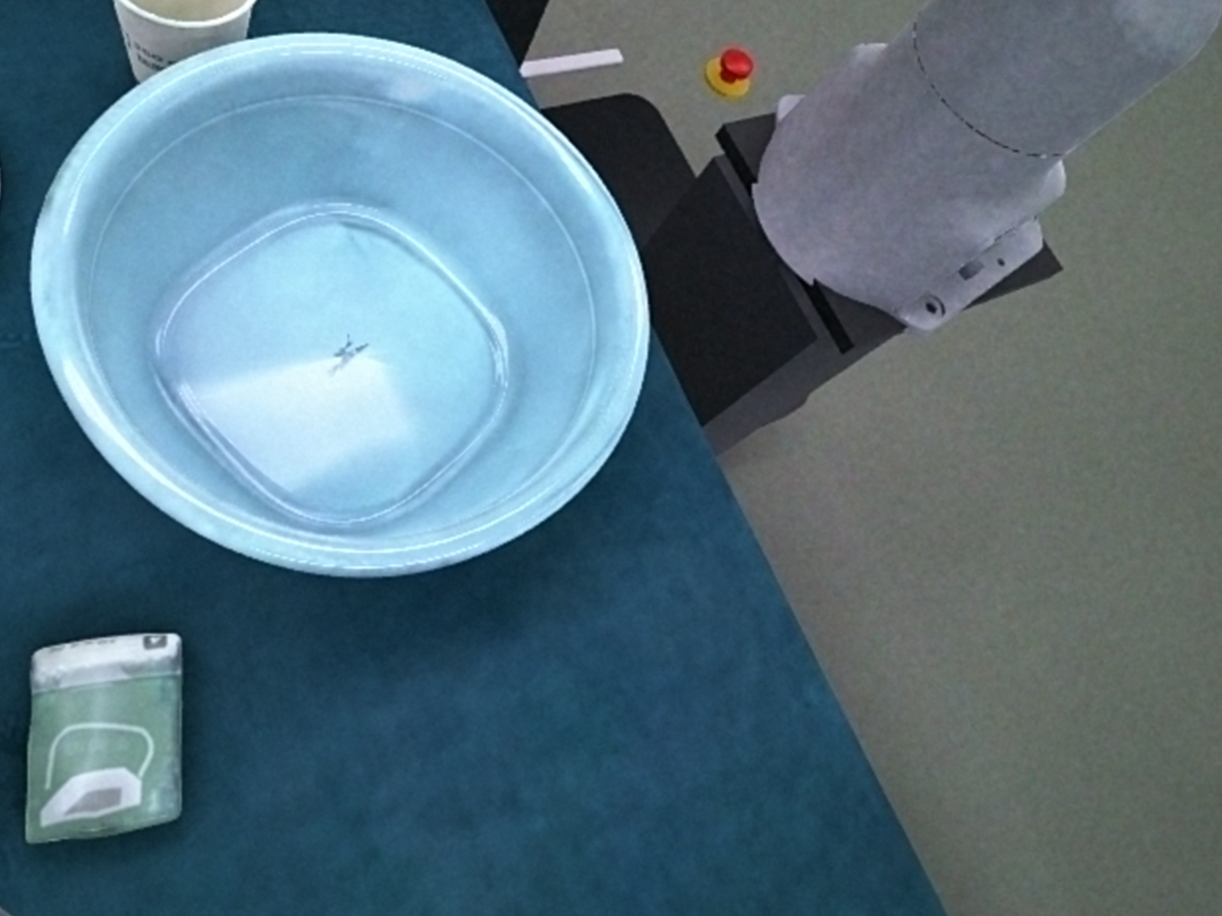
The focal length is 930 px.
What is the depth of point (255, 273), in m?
0.483
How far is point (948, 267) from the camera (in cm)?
54.4
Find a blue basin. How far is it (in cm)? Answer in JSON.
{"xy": [445, 352], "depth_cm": 49.4}
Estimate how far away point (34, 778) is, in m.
0.346
